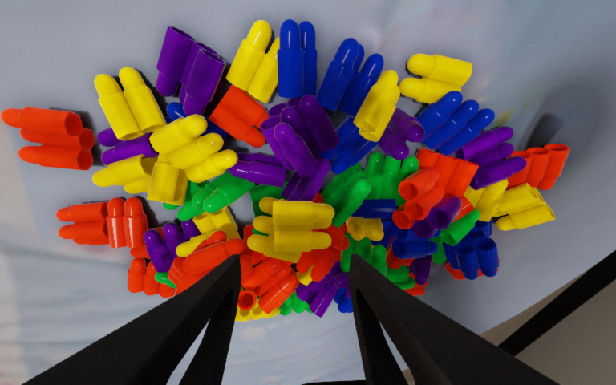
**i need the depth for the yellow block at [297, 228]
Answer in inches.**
~6.6 in

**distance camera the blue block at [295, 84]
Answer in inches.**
~5.7 in

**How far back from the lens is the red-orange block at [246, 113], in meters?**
~0.161 m

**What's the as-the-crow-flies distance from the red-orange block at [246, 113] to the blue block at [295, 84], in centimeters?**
~3.7 cm

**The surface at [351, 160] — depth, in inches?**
~7.2 in

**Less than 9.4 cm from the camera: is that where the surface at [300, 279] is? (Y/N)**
N

